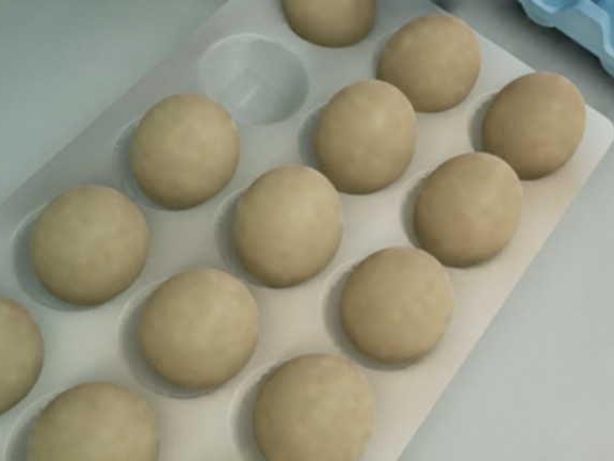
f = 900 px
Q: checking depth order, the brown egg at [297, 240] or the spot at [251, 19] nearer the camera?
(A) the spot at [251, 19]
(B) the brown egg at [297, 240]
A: B
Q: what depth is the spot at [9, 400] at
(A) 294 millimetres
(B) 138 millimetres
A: A
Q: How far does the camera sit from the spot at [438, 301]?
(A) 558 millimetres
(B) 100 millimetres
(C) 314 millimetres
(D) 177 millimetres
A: C
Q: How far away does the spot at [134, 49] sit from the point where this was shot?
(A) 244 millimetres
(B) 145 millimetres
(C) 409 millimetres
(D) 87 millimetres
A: C
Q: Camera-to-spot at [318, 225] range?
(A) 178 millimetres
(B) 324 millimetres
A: B
